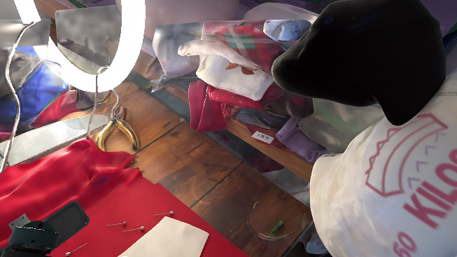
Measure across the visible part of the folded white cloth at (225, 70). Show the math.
Physical span: about 17.8 cm
Edge pixels: (183, 43), (263, 95)
Apparent span = sqrt((263 - 183)^2 + (95 - 43)^2) = 95 px
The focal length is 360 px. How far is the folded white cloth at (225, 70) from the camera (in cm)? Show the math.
Distance = focal length * physical span / apparent span = 360 * 17.8 / 95 = 67.5 cm
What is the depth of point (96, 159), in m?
0.780
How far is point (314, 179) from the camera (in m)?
0.614
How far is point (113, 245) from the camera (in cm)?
67.5
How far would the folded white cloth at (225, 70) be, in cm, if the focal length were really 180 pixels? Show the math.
Distance = focal length * physical span / apparent span = 180 * 17.8 / 95 = 33.7 cm
